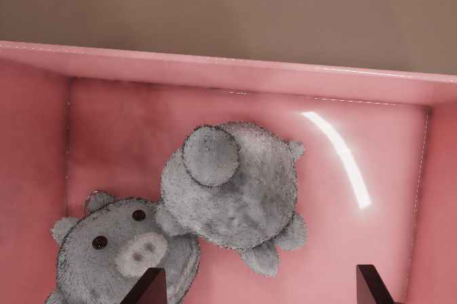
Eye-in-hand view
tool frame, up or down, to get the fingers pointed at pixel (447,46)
It's up in the gripper's frame.
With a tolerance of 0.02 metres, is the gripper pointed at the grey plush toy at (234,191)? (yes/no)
no
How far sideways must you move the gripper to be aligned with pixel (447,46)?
It's 0.139 metres right.
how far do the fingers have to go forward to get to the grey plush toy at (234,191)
Something like 0.033 metres.
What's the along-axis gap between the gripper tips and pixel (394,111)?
Close to 0.114 metres.
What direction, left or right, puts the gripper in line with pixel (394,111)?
right
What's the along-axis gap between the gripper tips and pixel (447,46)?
Pixel (447,46) is 0.117 metres ahead.
